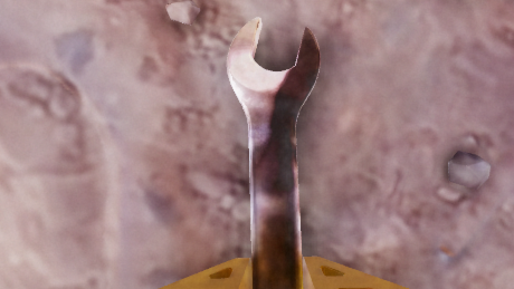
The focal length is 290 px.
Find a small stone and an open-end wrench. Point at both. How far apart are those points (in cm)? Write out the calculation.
Small stone: pixel (473, 166), depth ≈ 9.5 cm
Open-end wrench: pixel (265, 96), depth ≈ 8.9 cm
Offset in the image plane ≈ 7.2 cm
Depth offset = 9.5 - 8.9 = 0.6 cm
Total distance = √(offset in the image plane² + depth offset²) = √(7.2² + 0.6²) = 7.2 cm
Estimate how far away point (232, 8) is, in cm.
11.0
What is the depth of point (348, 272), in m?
0.074
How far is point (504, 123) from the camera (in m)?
0.102
